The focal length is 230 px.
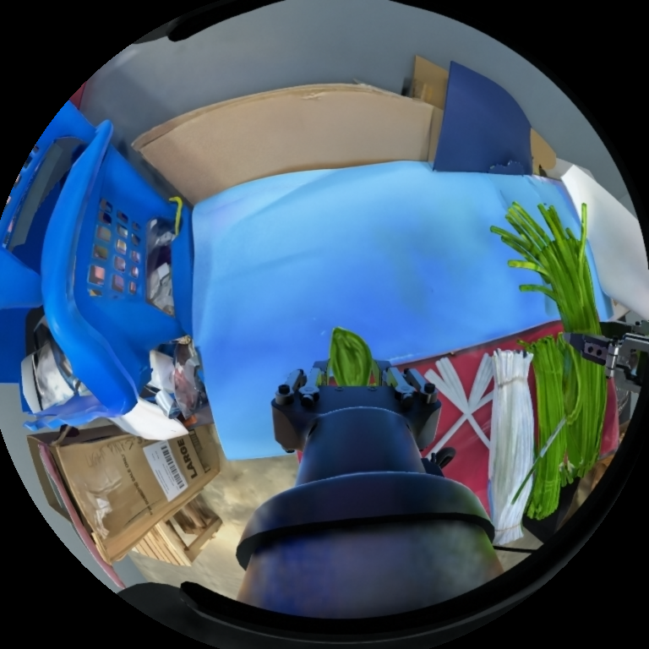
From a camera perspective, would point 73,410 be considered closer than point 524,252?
No

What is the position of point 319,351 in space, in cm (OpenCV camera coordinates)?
(-0.6, 3.2, 28.5)

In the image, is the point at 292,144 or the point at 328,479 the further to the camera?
the point at 292,144

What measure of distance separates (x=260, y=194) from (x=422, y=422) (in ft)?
1.183

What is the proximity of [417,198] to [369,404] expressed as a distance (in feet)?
1.076

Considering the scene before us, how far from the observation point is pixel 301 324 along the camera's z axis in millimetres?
292

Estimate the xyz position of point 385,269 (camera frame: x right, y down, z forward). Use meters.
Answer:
(0.080, -0.072, 0.295)

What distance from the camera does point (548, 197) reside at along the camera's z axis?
29.7 cm

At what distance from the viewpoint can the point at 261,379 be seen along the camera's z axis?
0.935 ft

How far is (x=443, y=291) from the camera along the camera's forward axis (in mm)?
286

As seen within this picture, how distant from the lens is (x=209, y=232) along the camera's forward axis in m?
0.315

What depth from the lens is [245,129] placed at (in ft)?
0.737

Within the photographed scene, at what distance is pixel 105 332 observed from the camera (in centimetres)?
17.3

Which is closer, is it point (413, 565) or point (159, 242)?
point (413, 565)

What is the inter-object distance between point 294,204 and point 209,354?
24.9 centimetres

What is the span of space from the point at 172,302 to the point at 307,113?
0.343m

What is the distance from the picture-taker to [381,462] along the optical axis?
0.183 ft

